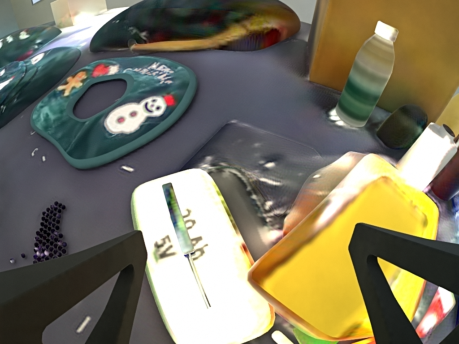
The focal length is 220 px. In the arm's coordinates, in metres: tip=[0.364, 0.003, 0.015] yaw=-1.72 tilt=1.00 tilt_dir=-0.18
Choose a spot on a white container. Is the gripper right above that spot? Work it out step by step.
White container: pixel (430, 149)
Spot straight below the gripper: (236, 277)
Offset right in the picture ≈ 0.227 m
Offset up in the picture ≈ 0.102 m
Picture right, in the arm's axes = (cos(yaw), sin(yaw)) = (cos(-1.72), sin(-1.72)) = (-0.149, -0.989)
Picture up, in the arm's axes = (-sin(yaw), cos(yaw)) = (0.989, -0.149)
Move = offset right × picture right + offset up × picture up = 0.227 × (-0.149, -0.989) + 0.102 × (0.989, -0.149) = (0.067, -0.240) m
Goal = tip + move = (0.364, 0.003) + (0.067, -0.240) = (0.431, -0.237) m
Length of the move = √(0.067² + (-0.240)²) = 0.249 m
Lined up (within 0.02 m)? 0.249 ≥ 0.02, so no
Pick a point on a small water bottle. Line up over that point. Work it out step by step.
Small water bottle: pixel (370, 75)
Spot straight below the gripper: (236, 277)
Offset right in the picture ≈ 0.174 m
Offset up in the picture ≈ 0.208 m
Picture right, in the arm's axes = (cos(yaw), sin(yaw)) = (cos(-1.72), sin(-1.72)) = (-0.149, -0.989)
Picture up, in the arm's axes = (-sin(yaw), cos(yaw)) = (0.989, -0.149)
Move = offset right × picture right + offset up × picture up = 0.174 × (-0.149, -0.989) + 0.208 × (0.989, -0.149) = (0.180, -0.203) m
Goal = tip + move = (0.364, 0.003) + (0.180, -0.203) = (0.544, -0.200) m
Length of the move = √(0.180² + (-0.203)²) = 0.271 m
Lined up already (within 0.02 m)? 0.271 ≥ 0.02, so no
